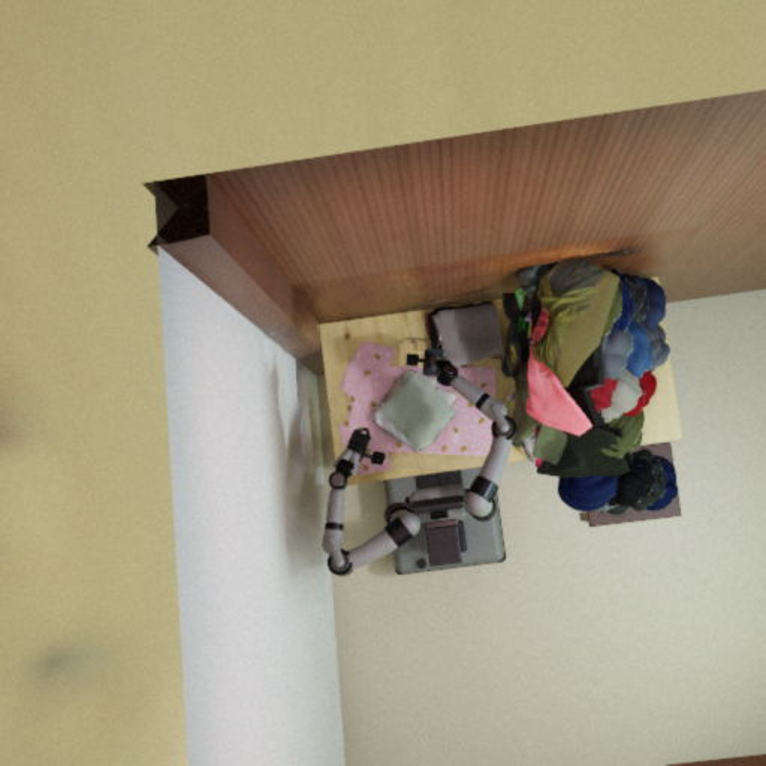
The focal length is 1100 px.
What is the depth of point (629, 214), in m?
3.277
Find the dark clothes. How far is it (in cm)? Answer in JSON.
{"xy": [624, 491], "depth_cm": 414.1}
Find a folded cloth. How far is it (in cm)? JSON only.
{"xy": [409, 410], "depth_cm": 418.0}
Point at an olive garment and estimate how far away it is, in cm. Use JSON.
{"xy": [582, 307], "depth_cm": 380.3}
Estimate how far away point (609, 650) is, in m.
4.830
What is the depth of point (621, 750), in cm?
478.3
